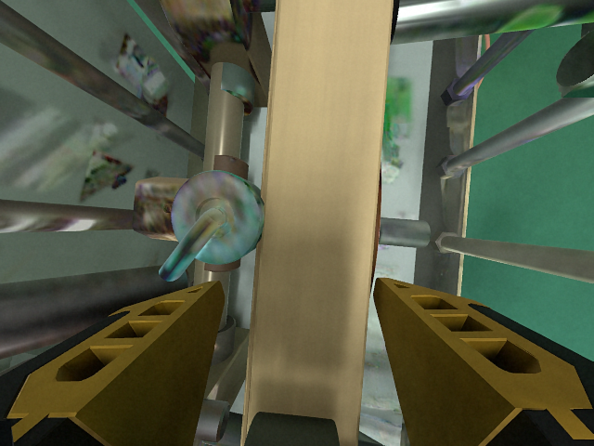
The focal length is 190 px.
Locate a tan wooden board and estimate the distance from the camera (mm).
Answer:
(308,110), 93 mm

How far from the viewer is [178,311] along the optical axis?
64mm

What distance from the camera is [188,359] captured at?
0.065 m

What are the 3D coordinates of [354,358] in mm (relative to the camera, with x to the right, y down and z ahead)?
(27, 65, 90)

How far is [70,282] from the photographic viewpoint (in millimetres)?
72

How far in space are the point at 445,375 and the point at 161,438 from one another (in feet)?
0.252

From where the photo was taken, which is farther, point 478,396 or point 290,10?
point 290,10

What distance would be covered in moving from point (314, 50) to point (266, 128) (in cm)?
4.3

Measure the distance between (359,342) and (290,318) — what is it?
34mm

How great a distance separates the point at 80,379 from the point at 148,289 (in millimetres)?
43

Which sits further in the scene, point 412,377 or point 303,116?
point 303,116

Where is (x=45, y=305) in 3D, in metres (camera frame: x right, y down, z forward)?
(-0.086, 0.028, 0.064)

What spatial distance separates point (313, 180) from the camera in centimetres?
9.3

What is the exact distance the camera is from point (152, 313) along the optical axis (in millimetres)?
69

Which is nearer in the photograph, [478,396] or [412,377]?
[478,396]

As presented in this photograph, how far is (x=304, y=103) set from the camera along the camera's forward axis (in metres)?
0.093

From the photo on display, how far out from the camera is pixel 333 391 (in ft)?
0.299

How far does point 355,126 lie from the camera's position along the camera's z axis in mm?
90
